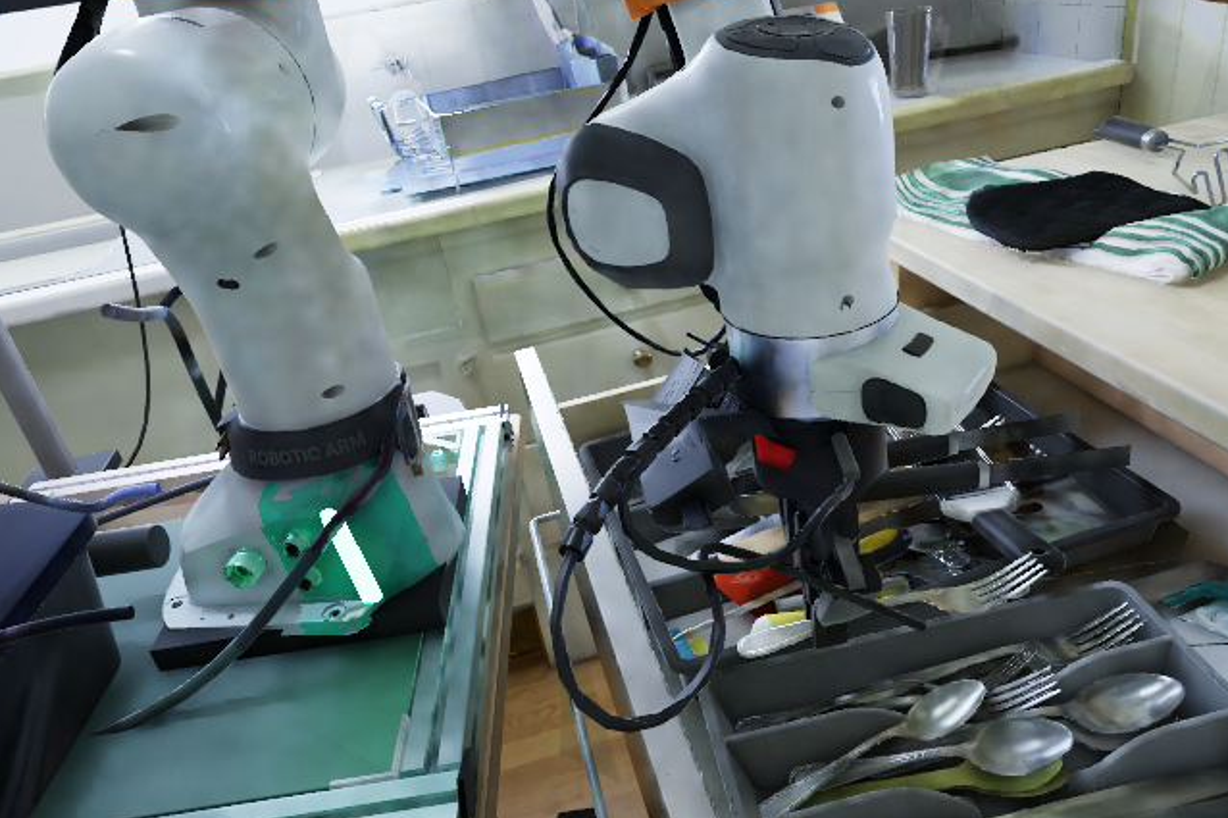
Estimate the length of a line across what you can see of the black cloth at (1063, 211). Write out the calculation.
True size: about 17.1 cm
Endpoints: (972, 226), (1170, 194)
Size in pixels = sqrt((1170 - 972)^2 + (226 - 194)^2) = 201 px
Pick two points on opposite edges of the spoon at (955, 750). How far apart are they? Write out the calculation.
True size: about 12.4 cm
Endpoints: (856, 759), (1073, 741)
Size in pixels = sqrt((1073 - 856)^2 + (759 - 741)^2) = 218 px
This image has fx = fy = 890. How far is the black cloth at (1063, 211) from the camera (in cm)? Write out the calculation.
Distance from the camera = focal length * true size / size in pixels = 890 * 17.1 / 201 = 75.7 cm
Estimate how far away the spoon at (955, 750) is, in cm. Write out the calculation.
Distance from the camera = focal length * true size / size in pixels = 890 * 12.4 / 218 = 50.6 cm
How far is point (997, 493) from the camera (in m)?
0.70
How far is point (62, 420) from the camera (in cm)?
129.3
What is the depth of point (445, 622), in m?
0.63
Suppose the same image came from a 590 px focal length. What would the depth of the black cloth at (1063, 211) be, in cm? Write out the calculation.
Distance from the camera = focal length * true size / size in pixels = 590 * 17.1 / 201 = 50.2 cm
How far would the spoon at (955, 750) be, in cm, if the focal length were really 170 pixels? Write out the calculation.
Distance from the camera = focal length * true size / size in pixels = 170 * 12.4 / 218 = 9.7 cm
